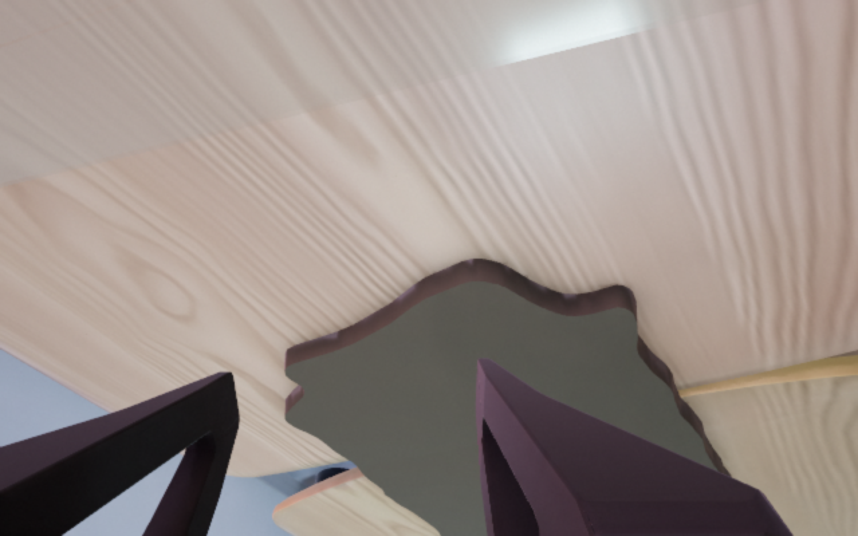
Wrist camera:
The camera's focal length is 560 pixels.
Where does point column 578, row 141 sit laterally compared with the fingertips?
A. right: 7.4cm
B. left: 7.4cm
A.

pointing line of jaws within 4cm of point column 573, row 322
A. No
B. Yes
A.

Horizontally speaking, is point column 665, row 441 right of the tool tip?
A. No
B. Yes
B.

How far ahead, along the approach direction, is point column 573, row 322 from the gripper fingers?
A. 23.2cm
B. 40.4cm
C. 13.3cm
C.

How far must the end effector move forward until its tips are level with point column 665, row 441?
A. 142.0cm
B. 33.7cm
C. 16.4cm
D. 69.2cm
C.

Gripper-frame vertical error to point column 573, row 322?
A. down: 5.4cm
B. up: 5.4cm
A.

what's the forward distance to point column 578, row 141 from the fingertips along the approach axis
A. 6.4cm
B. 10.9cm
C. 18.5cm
B.

